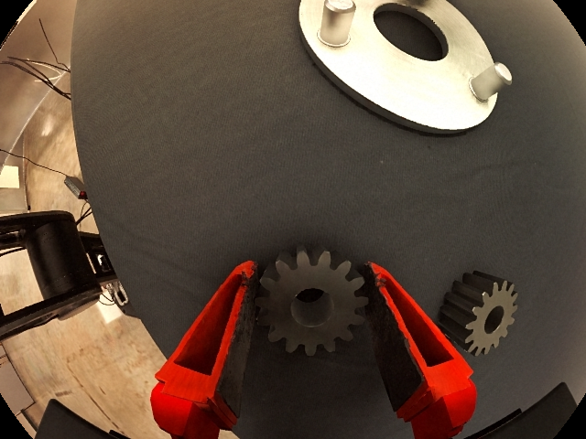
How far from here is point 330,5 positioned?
0.232ft

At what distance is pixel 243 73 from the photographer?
0.104 m

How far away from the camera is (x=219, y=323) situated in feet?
0.234

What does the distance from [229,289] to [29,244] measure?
456 mm

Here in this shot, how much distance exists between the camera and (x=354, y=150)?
0.104 metres

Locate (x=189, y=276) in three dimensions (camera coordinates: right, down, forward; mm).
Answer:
(-51, 28, 106)

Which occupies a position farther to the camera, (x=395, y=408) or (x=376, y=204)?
(x=376, y=204)

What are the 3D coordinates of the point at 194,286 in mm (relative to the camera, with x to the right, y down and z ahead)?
(-49, 33, 106)

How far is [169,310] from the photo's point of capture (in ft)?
0.349

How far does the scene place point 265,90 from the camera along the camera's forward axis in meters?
0.104

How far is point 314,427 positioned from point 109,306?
147.6cm

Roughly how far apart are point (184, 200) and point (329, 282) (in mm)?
77

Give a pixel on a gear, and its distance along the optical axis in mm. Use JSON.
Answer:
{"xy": [327, 273], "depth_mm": 79}

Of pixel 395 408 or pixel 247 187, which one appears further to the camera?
pixel 247 187

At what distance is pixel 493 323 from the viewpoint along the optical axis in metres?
0.083

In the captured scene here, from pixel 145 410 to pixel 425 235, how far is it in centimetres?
197.5

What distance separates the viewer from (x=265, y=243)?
105mm

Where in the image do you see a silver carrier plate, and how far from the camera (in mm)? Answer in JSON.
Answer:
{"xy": [460, 101], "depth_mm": 95}
